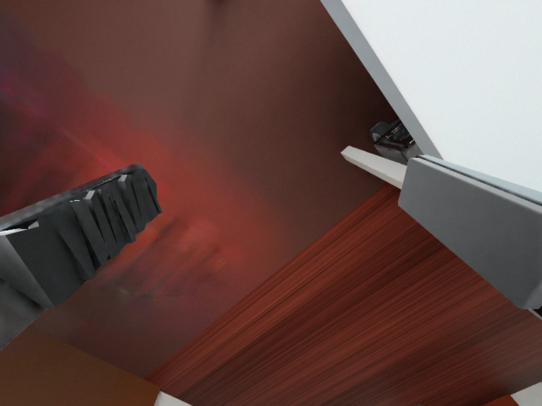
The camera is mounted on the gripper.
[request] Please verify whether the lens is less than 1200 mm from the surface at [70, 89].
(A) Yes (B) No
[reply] A
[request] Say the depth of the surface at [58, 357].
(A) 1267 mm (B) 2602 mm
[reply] A
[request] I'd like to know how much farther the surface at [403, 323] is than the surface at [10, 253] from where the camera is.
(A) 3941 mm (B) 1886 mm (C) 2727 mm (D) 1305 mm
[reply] D
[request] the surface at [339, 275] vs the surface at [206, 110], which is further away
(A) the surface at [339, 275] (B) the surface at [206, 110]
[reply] A
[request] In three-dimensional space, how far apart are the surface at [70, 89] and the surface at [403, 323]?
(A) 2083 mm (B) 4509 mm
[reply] A
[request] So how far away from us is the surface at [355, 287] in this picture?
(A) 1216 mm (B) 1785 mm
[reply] A
